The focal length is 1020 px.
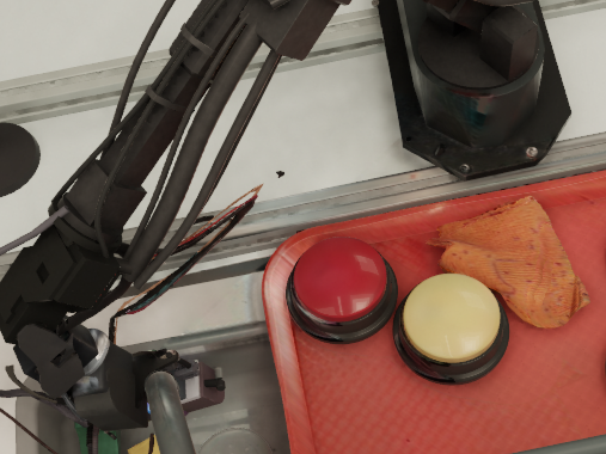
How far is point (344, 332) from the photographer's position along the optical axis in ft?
2.53

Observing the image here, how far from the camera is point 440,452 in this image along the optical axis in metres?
0.73

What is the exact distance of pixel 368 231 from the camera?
82.2 centimetres

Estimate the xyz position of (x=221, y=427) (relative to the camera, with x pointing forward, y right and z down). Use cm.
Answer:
(82.6, -6.6, 16.3)

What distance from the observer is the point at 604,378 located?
74.9cm

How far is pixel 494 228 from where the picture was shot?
0.81m

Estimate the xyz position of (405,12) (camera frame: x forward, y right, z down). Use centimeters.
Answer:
(83.3, 8.4, -17.6)

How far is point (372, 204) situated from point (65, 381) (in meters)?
0.29

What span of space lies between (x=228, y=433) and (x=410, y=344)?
0.18m

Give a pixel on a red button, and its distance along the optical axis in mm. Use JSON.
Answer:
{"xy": [347, 310], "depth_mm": 757}

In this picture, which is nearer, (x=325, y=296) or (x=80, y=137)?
(x=325, y=296)

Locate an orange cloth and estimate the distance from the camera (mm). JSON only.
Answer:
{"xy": [550, 287], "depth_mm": 784}

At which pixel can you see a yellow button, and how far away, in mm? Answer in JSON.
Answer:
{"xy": [458, 319], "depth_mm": 738}

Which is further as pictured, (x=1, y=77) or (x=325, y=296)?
(x=1, y=77)

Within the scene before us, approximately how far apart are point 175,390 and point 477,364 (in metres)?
0.23

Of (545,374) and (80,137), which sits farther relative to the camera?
(80,137)

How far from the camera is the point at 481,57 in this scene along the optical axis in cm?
79.0

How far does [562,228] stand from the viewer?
2.683 feet

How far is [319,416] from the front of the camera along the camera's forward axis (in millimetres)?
753

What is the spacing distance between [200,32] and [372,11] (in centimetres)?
38.8
